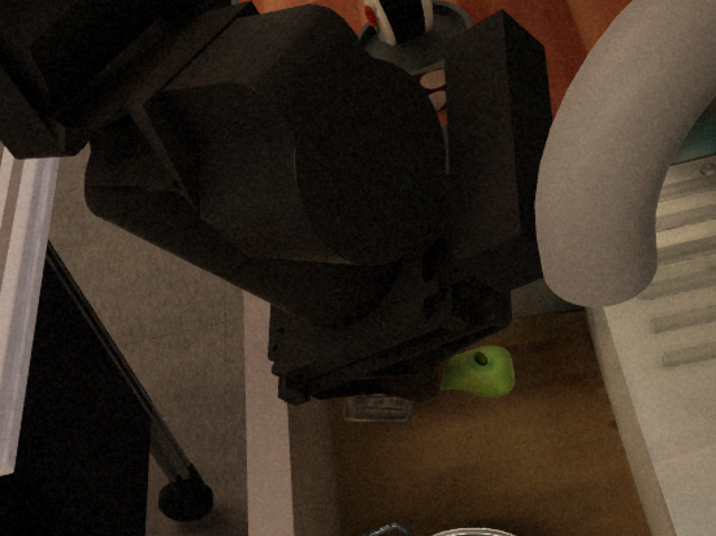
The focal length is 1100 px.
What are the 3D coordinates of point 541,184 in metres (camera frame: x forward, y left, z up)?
(0.240, -0.040, 0.018)

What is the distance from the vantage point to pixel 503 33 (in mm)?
363

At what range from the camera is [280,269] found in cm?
37.4

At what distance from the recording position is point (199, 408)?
46.31 inches

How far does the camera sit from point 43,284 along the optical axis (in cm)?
78.9

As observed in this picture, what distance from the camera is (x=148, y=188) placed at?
1.097 feet

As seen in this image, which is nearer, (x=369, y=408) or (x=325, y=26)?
(x=325, y=26)

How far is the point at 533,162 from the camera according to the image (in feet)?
1.131

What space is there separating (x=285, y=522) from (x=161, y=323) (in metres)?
0.849

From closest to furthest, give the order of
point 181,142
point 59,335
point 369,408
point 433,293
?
point 181,142
point 433,293
point 369,408
point 59,335

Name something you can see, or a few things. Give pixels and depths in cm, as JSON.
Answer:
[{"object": "tap spout", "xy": [610, 139], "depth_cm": 22.4}, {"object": "spatula", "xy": [467, 373], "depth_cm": 49.5}]

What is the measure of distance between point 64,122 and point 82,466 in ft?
1.650

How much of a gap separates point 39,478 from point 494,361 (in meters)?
0.437

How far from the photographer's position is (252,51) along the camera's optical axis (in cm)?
29.1

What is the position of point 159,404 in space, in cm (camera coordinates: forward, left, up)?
(119.4, 21.7, -14.9)

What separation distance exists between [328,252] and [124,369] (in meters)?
0.653

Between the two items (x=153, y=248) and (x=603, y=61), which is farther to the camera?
(x=153, y=248)

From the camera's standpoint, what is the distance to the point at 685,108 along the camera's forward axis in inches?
8.78
